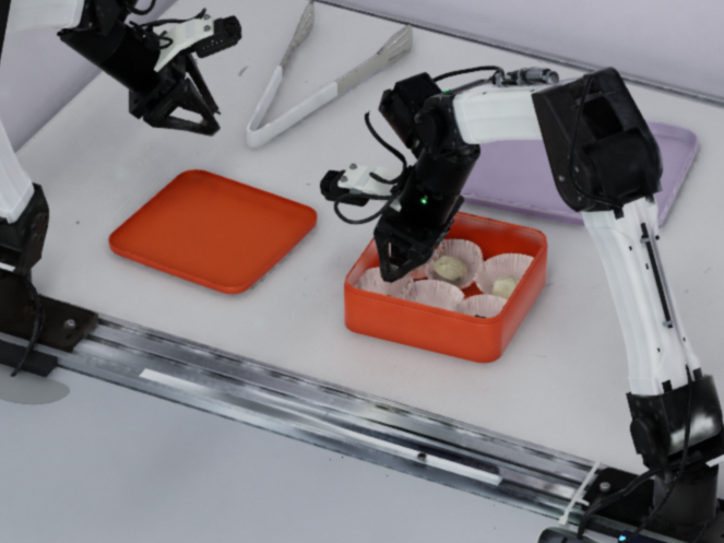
Based on this photo, what's the distance between the orange square lid at column 182, row 220 and the orange box at column 497, row 234?
(A) 0.37 m (B) 0.21 m (C) 0.12 m
(A)

Less than 7 m from the camera: is that where the orange box at column 497, row 234 is?
(A) No (B) Yes
(B)

How far away does the white oval chocolate at column 442, row 263 sit from the point where this was shot?
(A) 2.21 m (B) 3.70 m (C) 6.19 m
(B)

